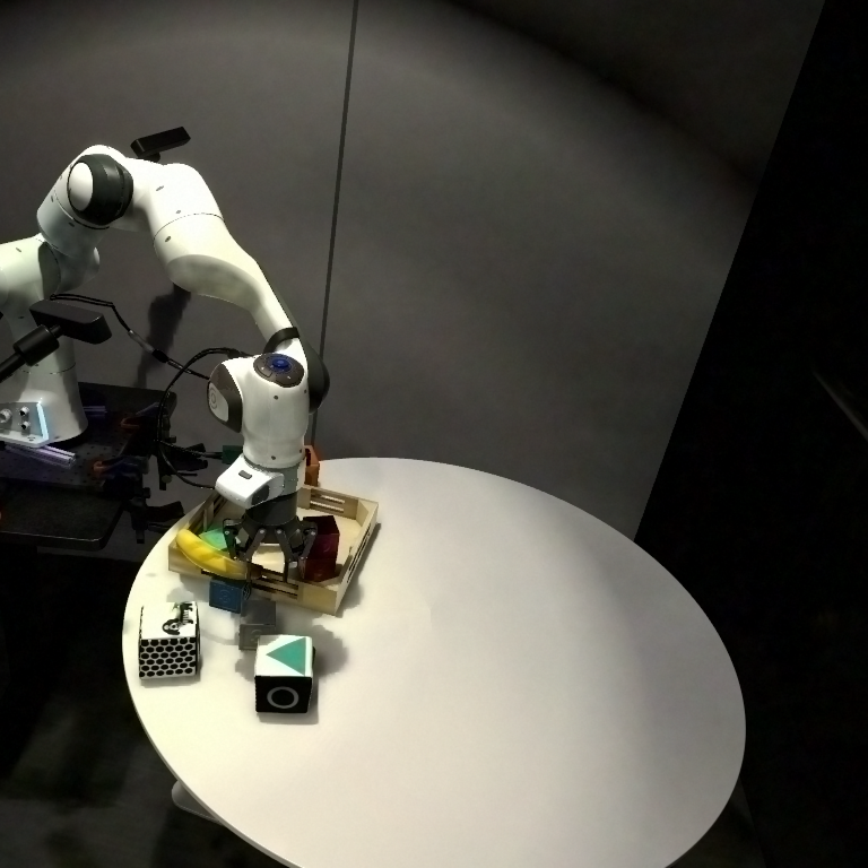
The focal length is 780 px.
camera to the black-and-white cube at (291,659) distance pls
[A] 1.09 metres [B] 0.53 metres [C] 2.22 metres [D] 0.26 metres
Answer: [A] 1.09 metres
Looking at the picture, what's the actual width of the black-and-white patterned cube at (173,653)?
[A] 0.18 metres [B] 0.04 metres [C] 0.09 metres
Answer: [C] 0.09 metres
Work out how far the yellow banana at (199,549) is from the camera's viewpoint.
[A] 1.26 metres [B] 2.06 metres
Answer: [A] 1.26 metres
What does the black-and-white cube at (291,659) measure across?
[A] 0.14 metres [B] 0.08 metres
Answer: [B] 0.08 metres
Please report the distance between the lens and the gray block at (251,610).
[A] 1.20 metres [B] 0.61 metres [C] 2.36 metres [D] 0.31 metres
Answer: [A] 1.20 metres
